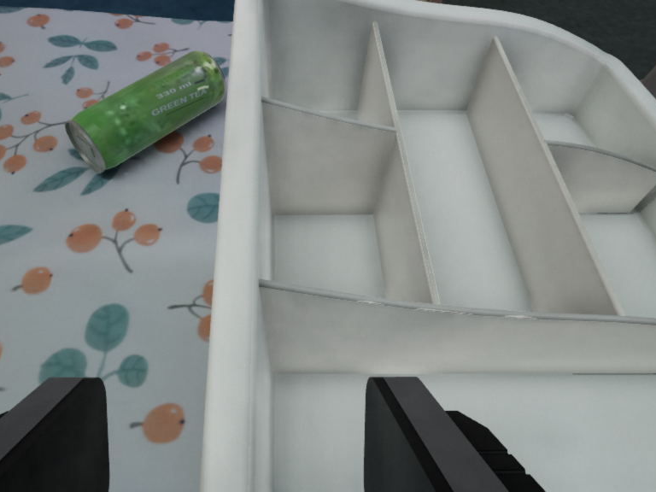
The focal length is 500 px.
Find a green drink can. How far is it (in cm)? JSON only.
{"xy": [101, 133], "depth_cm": 42.1}
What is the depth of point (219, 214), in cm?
10.8
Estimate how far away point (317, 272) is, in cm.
16.6
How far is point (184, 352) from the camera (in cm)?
35.9
